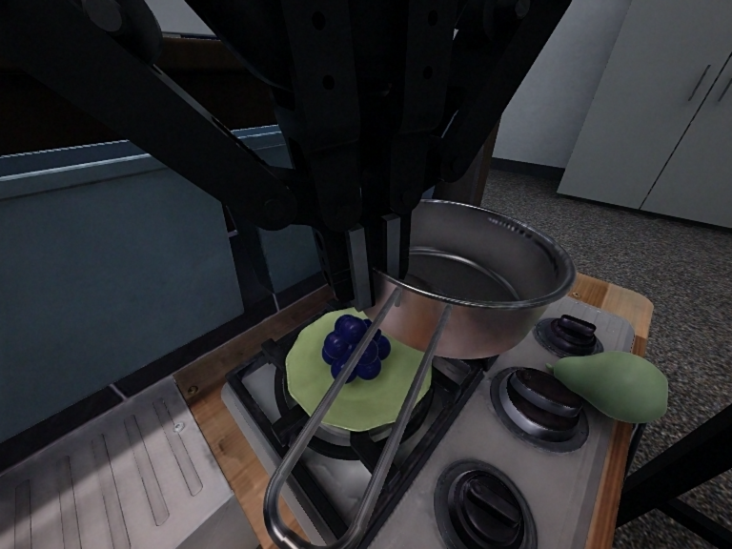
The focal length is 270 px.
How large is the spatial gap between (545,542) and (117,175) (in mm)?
255

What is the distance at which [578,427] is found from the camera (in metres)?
0.170

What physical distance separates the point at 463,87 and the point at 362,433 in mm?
167

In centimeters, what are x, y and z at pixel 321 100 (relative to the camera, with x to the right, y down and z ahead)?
(-0.9, -3.5, 5.5)

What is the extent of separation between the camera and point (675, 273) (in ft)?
3.965

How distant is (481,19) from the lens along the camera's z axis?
73mm

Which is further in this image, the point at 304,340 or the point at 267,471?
the point at 304,340

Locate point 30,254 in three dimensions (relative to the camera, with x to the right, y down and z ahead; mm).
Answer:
(-133, -8, 109)

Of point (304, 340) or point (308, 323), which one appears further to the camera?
point (308, 323)

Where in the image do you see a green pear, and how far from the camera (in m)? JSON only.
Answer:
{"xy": [614, 377], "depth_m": 0.164}

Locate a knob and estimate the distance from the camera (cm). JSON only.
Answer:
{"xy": [486, 498], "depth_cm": 12.9}

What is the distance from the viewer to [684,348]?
88.2 centimetres

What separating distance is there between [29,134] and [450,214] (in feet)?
1.067

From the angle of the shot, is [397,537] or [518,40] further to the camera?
[397,537]

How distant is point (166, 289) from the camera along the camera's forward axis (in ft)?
0.513

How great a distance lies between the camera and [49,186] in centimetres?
10.1

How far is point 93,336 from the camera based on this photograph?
143 millimetres

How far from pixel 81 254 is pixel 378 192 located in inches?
5.28

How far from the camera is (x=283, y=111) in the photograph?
0.232ft
